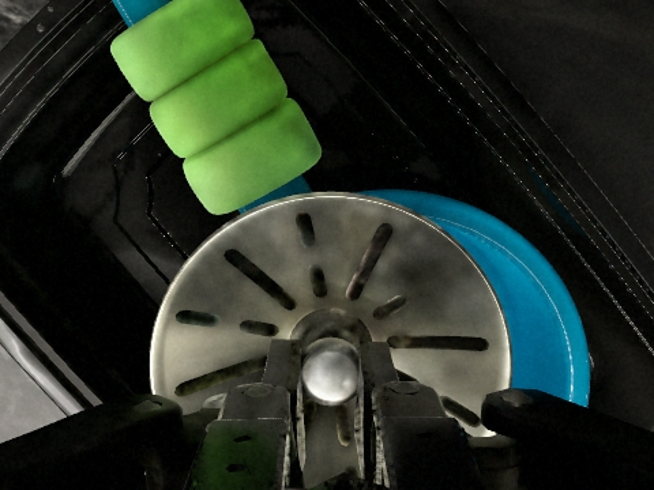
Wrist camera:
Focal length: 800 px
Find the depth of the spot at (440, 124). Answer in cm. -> approx. 24.9 cm
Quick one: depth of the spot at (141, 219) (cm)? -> approx. 27.0 cm
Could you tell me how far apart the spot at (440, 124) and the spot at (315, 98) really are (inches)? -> approx. 1.7 in
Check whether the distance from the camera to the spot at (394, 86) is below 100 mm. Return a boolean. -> false
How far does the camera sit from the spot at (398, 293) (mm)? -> approx. 190 mm
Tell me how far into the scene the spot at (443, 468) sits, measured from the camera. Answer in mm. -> approx. 102 mm
